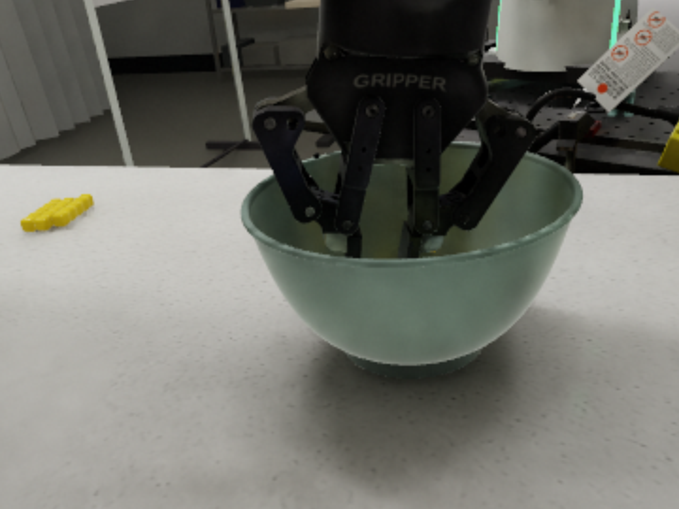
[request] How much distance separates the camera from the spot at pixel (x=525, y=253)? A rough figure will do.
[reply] 0.31 metres
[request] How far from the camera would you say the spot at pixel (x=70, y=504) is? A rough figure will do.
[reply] 0.30 metres
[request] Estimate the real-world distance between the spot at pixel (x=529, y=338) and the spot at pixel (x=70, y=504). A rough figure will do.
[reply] 0.24 metres
